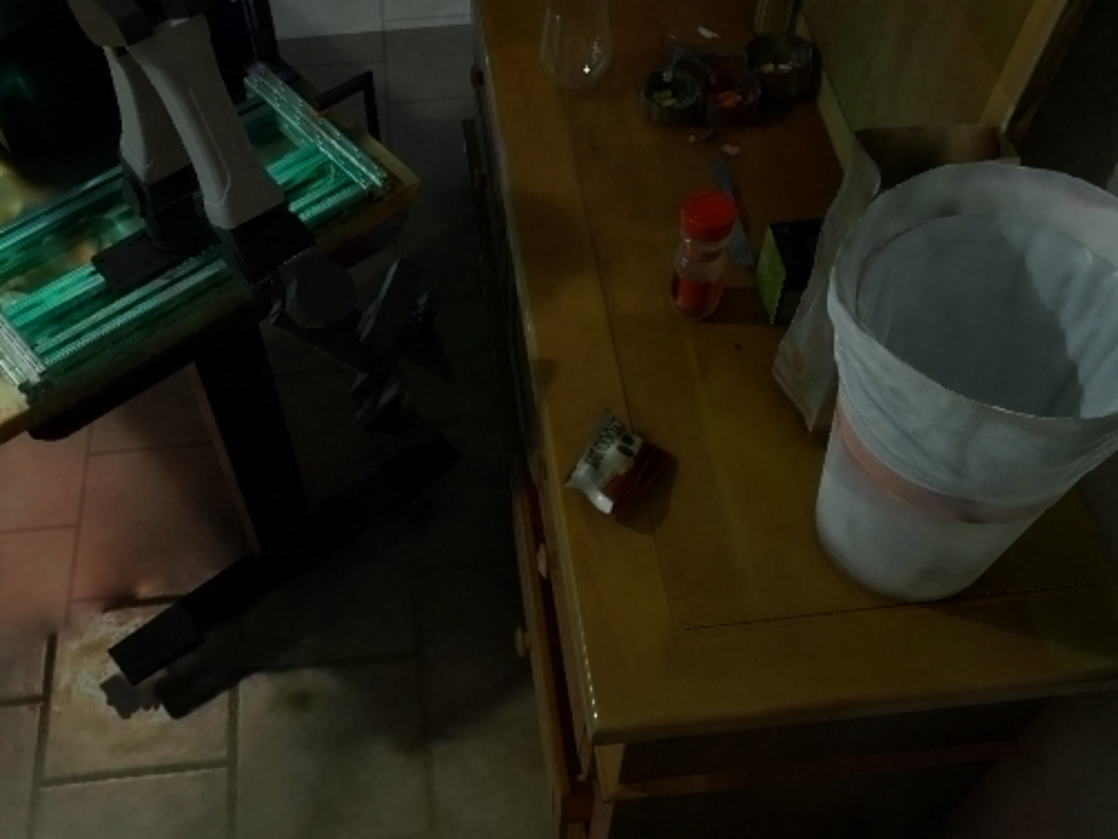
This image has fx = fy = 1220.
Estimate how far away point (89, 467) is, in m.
2.250
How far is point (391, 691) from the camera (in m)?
1.991
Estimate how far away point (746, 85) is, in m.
1.461
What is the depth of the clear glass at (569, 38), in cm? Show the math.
True size ~ 7.9 cm
Edges: (541, 38), (609, 38)
Size in the image = 609 - 541 = 68 px
Depth = focal length * true size / size in the image = 1220 * 7.9 / 68 = 141.7 cm
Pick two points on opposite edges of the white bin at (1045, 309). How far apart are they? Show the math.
True size ~ 23.8 cm
Edges: (849, 233), (1075, 481)
Size in the image = sqrt((1075 - 849)**2 + (481 - 233)**2) = 336 px
